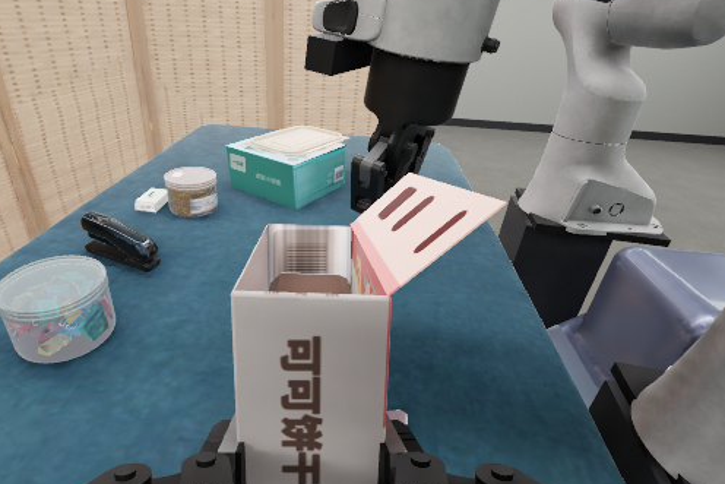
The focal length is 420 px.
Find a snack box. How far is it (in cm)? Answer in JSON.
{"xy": [312, 386], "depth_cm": 11.6}
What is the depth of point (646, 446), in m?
0.352
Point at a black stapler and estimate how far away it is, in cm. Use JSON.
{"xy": [119, 237], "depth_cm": 54.9}
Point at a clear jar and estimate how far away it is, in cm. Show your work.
Pixel: (177, 201)
Opposite edges: (168, 202), (217, 199)
Size in pixels = √((217 − 168)² + (202 − 199)²) = 49 px
Real size ≈ 8.1 cm
Distance = focal length × real size ÷ size in pixels = 420 × 8.1 ÷ 49 = 69.4 cm
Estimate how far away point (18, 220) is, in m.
1.163
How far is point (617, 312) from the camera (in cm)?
60.6
